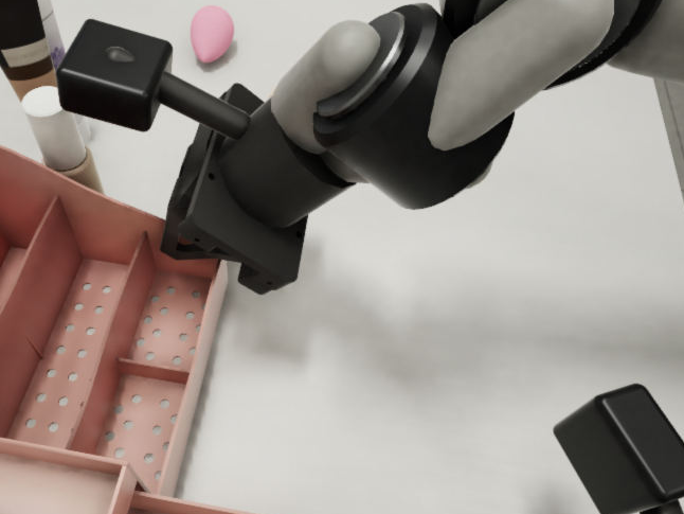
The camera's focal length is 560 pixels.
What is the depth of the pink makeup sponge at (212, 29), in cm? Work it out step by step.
Real size ≈ 4.7 cm
Edge pixels: (212, 5), (212, 61)
Apparent size = 61 − 5 = 56 px
Depth = focal length × real size ÷ apparent size = 560 × 4.7 ÷ 56 = 47.0 cm
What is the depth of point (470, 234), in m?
0.41
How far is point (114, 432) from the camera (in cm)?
32.7
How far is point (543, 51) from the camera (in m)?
0.16
